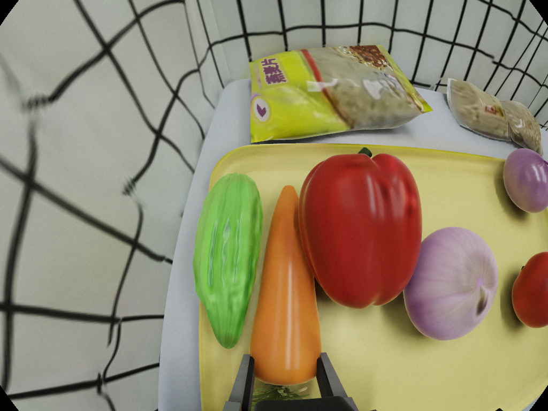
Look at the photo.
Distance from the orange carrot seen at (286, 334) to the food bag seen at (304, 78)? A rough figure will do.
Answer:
22 centimetres
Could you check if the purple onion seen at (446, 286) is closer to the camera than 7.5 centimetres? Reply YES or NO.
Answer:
NO
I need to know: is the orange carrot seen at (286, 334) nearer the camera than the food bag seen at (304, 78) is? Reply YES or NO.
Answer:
YES
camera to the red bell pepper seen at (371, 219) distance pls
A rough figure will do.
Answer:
10 centimetres
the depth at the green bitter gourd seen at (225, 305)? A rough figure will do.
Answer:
12 centimetres
